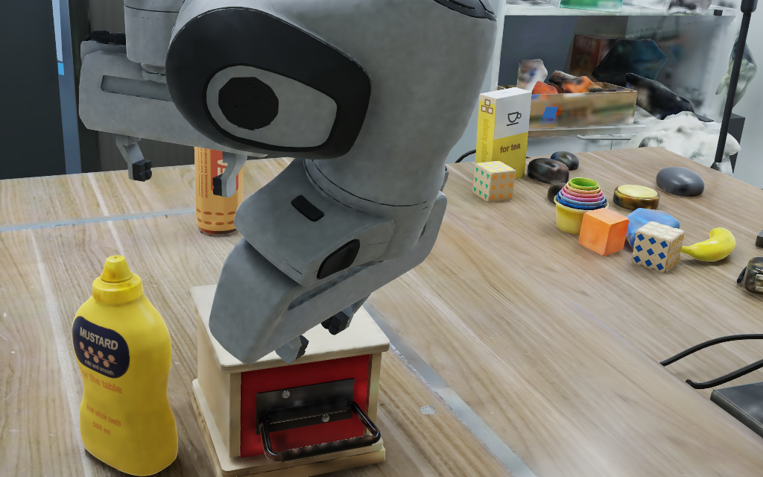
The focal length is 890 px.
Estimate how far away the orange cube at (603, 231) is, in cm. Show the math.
Real size ≈ 7.1 cm
Edges: (581, 226), (625, 236)
Size in the image = sqrt((625 - 581)^2 + (236 - 226)^2) = 45 px
Depth = focal length * real size / size in the image = 890 * 7.1 / 45 = 140.4 cm
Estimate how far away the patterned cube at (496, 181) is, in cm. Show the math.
Real size ≈ 7.3 cm
Edges: (473, 179), (514, 183)
Size in the image = sqrt((514 - 473)^2 + (183 - 179)^2) = 41 px
Depth = focal length * real size / size in the image = 890 * 7.3 / 41 = 158.5 cm
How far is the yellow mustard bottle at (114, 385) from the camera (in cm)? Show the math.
Real size ≈ 7.7 cm
Edges: (83, 388), (167, 382)
Size in the image = sqrt((167 - 83)^2 + (388 - 382)^2) = 84 px
Depth = focal length * real size / size in the image = 890 * 7.7 / 84 = 81.6 cm
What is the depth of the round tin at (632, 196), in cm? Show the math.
Real size ≈ 8.1 cm
Edges: (614, 193), (659, 202)
Size in the image = sqrt((659 - 614)^2 + (202 - 193)^2) = 46 px
Depth = focal length * real size / size in the image = 890 * 8.1 / 46 = 156.7 cm
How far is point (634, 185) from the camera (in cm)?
164.4
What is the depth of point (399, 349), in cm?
101.6
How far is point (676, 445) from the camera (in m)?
0.873
